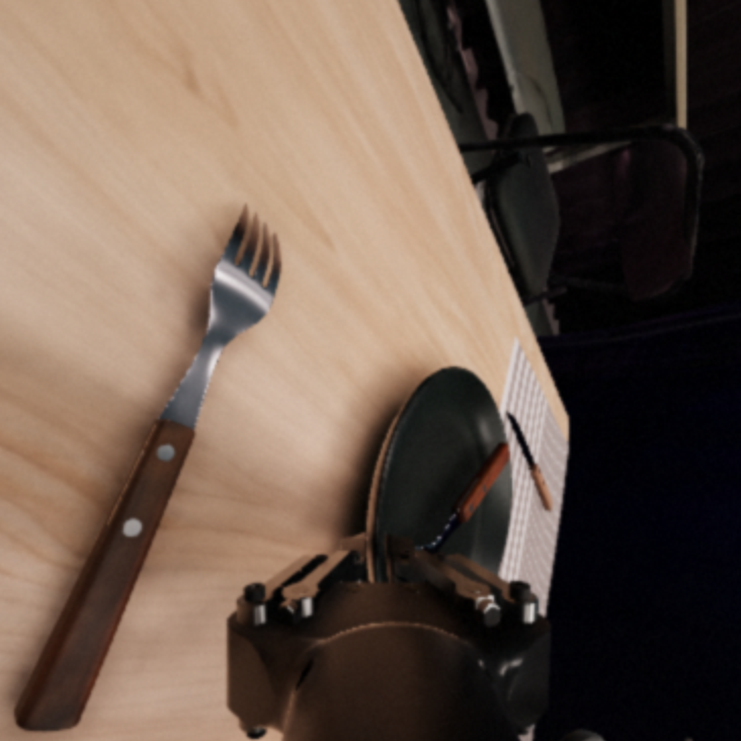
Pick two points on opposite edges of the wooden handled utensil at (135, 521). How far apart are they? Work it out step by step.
Physical span: about 18.9 cm
Endpoints: (40, 730), (269, 230)
Apparent span = sqrt((269 - 40)^2 + (730 - 230)^2) = 550 px
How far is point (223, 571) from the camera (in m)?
0.18
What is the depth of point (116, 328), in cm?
14.3
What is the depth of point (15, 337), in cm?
12.1
